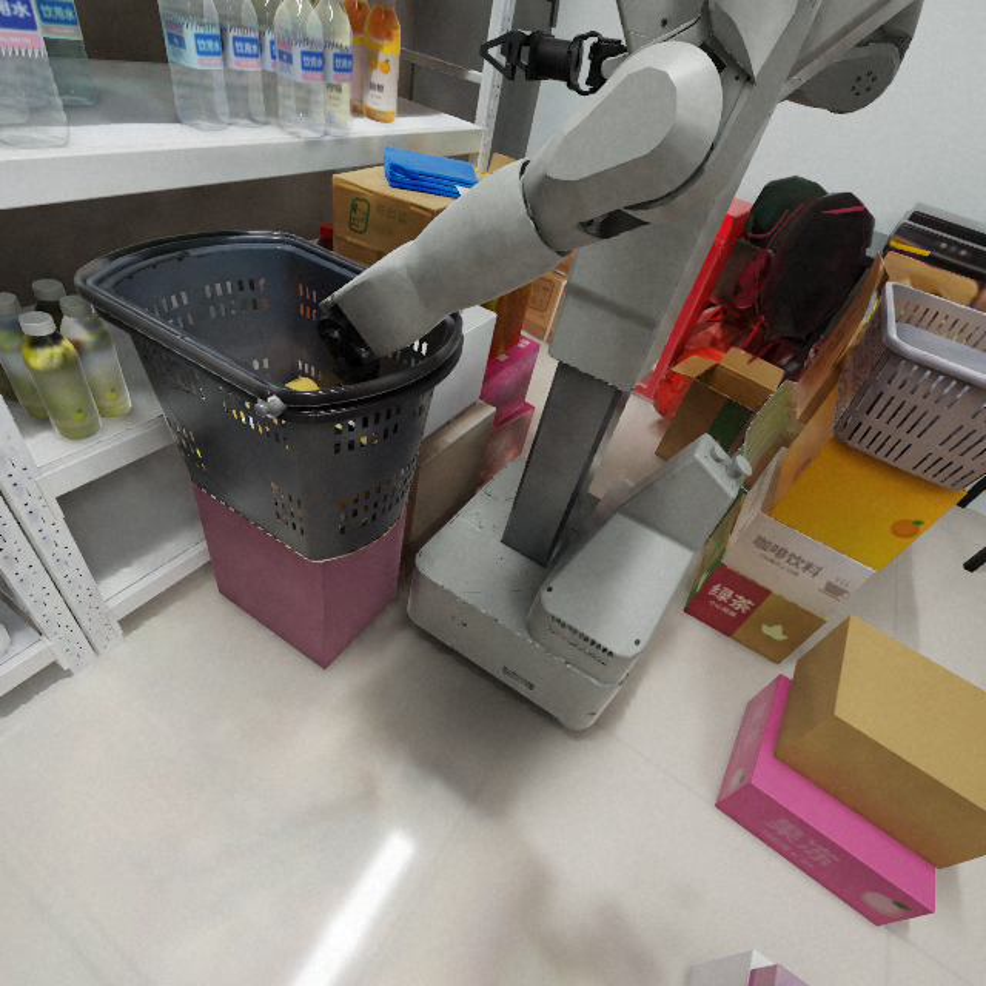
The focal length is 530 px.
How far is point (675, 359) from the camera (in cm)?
226.6
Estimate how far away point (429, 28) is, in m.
1.64
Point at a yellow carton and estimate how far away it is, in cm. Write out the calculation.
Pixel: (826, 504)
Edge pixels: (793, 441), (914, 540)
Size in pixels = √((914 − 793)² + (540 − 441)²) = 156 px
Physical size ≈ 36.4 cm
Distance = focal length × physical size / size in pixels = 530 × 36.4 / 156 = 123.7 cm
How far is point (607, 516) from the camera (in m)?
1.04
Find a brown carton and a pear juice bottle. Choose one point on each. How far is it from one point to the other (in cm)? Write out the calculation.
Brown carton: at (886, 763), depth ≈ 93.3 cm
Pear juice bottle: at (59, 373), depth ≈ 79.3 cm
Gap across the image ≈ 148.3 cm
Depth gap = 93.3 − 79.3 = 14.0 cm
Total distance = √(gap across the image² + depth gap²) = √(148.3² + 14.0²) = 149.0 cm
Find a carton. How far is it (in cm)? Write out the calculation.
Pixel: (780, 563)
Edge pixels: (745, 495), (841, 602)
Size in pixels = √((841 − 745)² + (602 − 495)²) = 144 px
Physical size ≈ 37.2 cm
Distance = focal length × physical size / size in pixels = 530 × 37.2 / 144 = 136.9 cm
